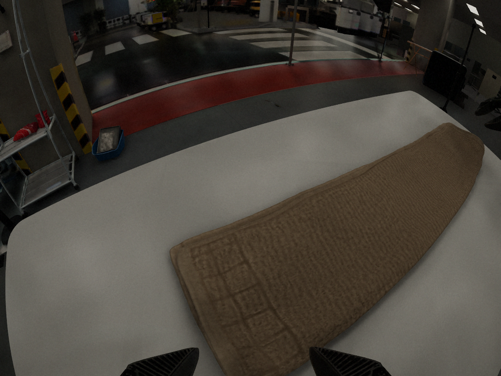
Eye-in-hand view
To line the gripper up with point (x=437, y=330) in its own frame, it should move 220 mm to the right and 51 mm down.
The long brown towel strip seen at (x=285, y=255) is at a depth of 232 mm.
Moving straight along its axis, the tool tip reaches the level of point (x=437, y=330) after 38 mm.
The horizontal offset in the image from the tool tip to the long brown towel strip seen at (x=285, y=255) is 35 mm to the right.
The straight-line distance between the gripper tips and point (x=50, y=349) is 236 mm.
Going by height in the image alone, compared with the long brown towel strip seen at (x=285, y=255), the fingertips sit lower.
